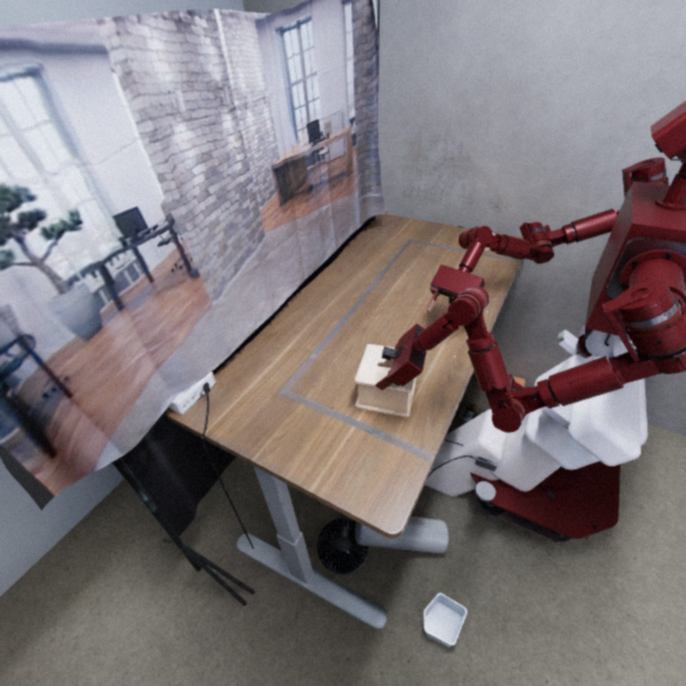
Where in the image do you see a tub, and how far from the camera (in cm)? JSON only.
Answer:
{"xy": [441, 626], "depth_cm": 143.1}

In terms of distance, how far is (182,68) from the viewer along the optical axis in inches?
33.39

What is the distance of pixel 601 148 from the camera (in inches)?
57.74

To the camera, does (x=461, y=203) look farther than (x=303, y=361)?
Yes

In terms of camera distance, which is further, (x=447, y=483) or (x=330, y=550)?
(x=447, y=483)

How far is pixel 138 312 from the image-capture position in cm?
90.6

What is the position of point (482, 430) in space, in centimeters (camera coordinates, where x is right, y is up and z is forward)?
(54.4, -34.0, 154.3)

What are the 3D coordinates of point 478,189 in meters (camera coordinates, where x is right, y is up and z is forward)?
(0.605, 0.687, 1.772)

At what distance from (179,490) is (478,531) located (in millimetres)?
1214

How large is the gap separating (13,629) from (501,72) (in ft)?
9.122

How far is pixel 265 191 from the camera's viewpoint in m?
1.174

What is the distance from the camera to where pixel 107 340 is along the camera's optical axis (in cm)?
85.9

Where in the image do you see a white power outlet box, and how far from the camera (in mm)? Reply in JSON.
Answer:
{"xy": [189, 396], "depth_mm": 1115}

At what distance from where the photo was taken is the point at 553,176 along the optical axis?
1597 millimetres

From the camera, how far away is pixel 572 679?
4.292ft

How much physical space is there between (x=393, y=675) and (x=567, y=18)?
2.266 meters

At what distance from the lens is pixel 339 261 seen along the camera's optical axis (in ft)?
5.649

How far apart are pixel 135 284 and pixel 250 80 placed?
0.599 metres

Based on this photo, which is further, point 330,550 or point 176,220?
point 330,550
